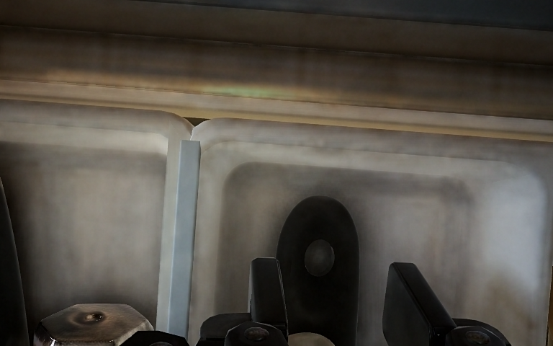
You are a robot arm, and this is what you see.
The distance between the camera and the spot at pixel (307, 51) comes out to 11.9 cm.
The distance between the camera and the spot at pixel (520, 28) comes out to 9.2 cm.
The distance between the camera and the spot at pixel (214, 11) comes out to 9.6 cm.
The distance between the camera and the spot at pixel (203, 290) comes out to 18.1 cm.
The distance between the camera and the spot at pixel (453, 256) comes out to 20.2 cm.
The distance between the camera and the spot at pixel (540, 115) comes out to 12.0 cm.
The range from the camera to the spot at pixel (129, 250) is 20.4 cm.
